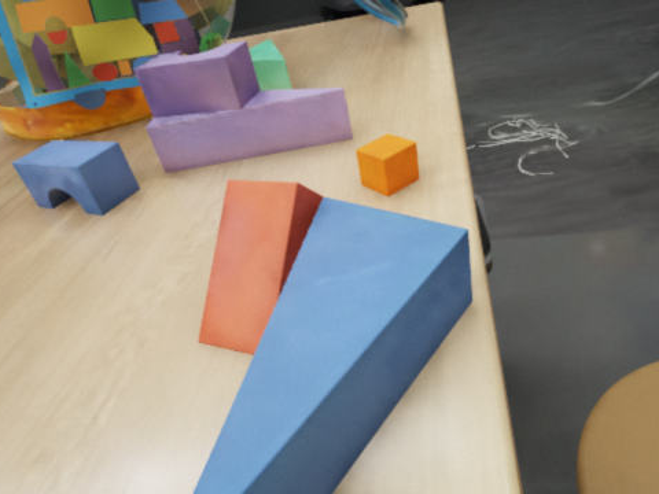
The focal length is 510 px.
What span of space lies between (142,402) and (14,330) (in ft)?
0.35

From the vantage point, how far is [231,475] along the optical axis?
0.418 feet

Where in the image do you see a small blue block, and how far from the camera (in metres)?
(72, 173), 0.341 metres

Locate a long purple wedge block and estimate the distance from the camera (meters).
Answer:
(265,121), 0.368 meters

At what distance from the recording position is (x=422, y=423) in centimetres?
17.0

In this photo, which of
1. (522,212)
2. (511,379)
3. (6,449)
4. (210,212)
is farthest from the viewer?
(522,212)

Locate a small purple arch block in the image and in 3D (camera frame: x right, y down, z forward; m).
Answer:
(217, 76), at (-0.077, -0.118, 0.351)

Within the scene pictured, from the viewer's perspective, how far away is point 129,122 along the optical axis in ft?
1.70

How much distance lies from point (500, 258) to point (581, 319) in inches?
14.81

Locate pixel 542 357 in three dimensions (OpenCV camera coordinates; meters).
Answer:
(0.599, 0.310, 1.405)

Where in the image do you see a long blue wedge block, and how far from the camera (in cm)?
(412,277), 17.5 cm

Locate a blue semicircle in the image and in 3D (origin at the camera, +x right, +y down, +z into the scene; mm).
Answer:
[88,98], at (-237, -147, 505)

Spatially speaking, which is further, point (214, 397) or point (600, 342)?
point (600, 342)

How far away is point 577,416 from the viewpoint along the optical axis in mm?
1239

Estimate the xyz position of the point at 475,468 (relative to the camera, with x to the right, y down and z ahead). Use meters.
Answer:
(0.045, 0.068, 0.154)

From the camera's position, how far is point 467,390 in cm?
17.7

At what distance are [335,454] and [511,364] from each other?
4.537ft

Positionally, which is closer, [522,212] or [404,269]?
[404,269]

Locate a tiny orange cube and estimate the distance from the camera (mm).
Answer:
[396,168], 291 mm

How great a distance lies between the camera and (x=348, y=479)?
16.0 centimetres

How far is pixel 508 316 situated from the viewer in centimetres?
155.8

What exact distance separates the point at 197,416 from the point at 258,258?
68 mm

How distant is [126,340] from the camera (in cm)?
23.9
